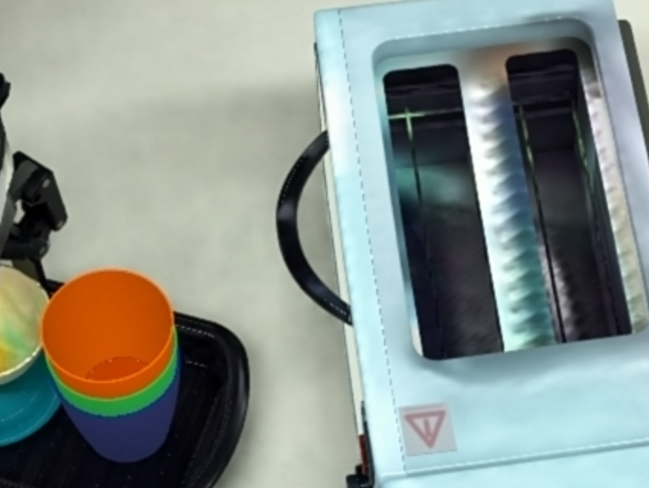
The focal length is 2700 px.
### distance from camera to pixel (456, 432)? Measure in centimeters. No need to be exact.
143 centimetres

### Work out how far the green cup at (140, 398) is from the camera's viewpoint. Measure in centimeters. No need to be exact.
158 centimetres

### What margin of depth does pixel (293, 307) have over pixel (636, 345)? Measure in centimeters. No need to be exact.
27 centimetres

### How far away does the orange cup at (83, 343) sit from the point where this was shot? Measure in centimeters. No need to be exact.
163 centimetres

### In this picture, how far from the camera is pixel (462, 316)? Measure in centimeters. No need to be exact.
166 centimetres

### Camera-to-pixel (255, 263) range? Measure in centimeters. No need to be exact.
174 centimetres

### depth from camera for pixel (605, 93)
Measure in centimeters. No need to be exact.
155 centimetres

